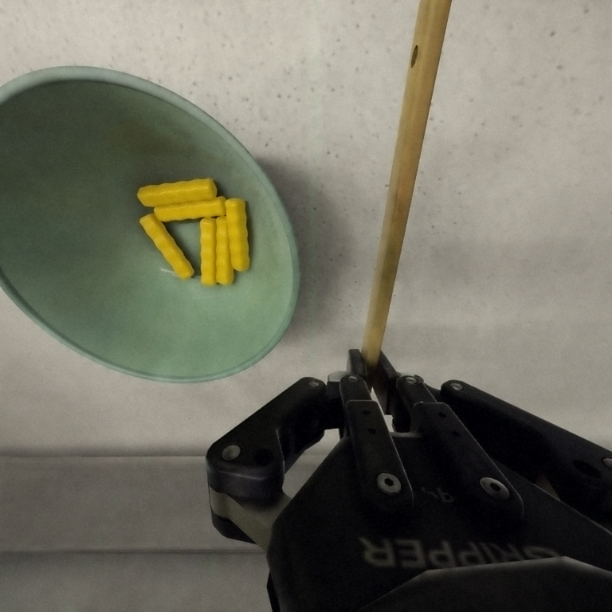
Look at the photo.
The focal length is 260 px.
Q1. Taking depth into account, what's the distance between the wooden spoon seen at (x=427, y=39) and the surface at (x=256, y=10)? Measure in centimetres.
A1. 13

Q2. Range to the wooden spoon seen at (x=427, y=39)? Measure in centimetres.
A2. 8

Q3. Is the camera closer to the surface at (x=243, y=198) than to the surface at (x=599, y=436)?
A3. yes

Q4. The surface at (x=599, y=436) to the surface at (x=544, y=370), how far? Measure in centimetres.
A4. 18

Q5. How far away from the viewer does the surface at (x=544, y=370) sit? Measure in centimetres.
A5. 29

